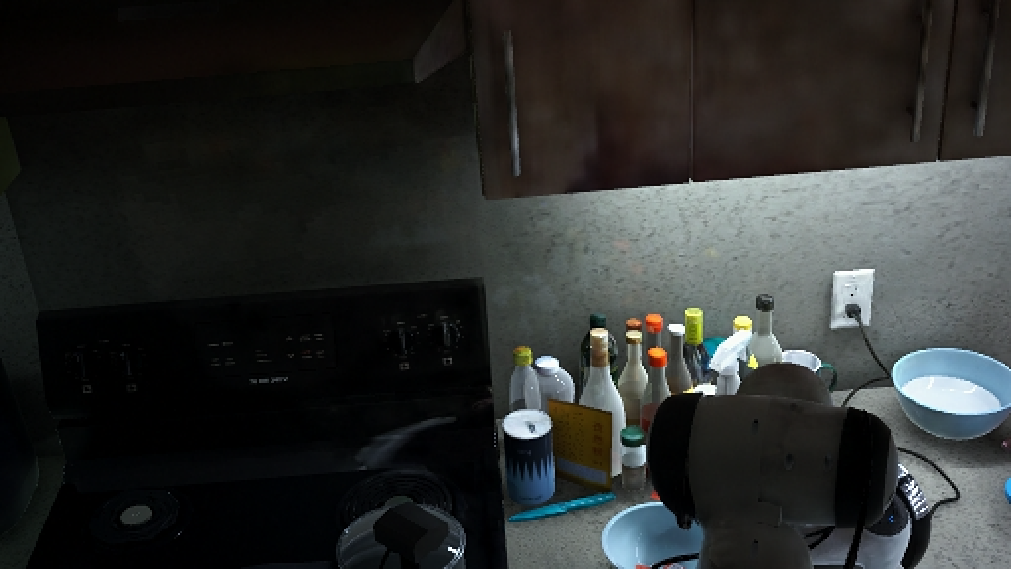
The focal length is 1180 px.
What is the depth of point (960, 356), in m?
2.178
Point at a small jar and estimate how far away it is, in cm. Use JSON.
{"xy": [630, 465], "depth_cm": 198.9}
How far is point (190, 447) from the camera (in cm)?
207.9
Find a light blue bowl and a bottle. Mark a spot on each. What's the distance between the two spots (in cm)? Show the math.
Light blue bowl: at (952, 427), depth: about 203.0 cm
Bottle: at (563, 390), depth: about 200.1 cm
Offset across the image: about 67.5 cm
Depth offset = 203.0 - 200.1 = 2.9 cm
Total distance = sqrt(offset across the image^2 + depth offset^2) = sqrt(67.5^2 + 2.9^2) = 67.6 cm
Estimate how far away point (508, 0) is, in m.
1.577
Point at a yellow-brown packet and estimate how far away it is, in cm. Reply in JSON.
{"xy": [577, 429], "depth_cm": 198.9}
